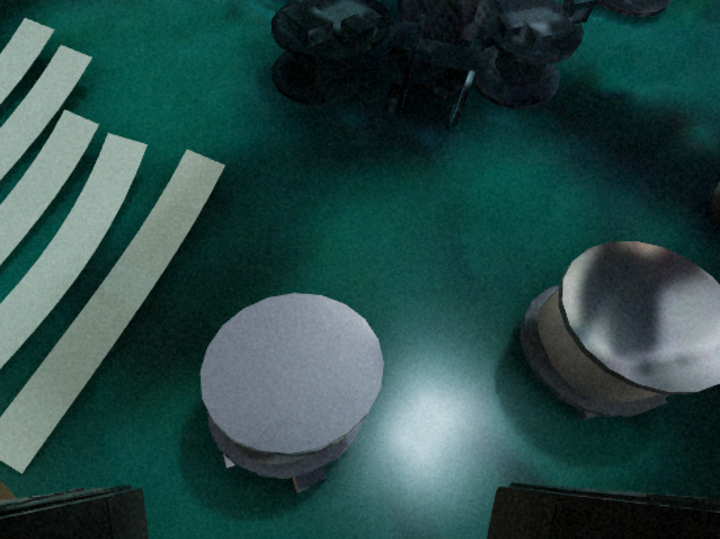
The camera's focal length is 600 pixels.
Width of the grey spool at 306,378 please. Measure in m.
Best guess: 0.033 m.
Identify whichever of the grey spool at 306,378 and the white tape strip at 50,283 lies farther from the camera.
The more distant is the white tape strip.
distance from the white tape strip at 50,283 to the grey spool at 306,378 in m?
About 0.075 m, straight-line.
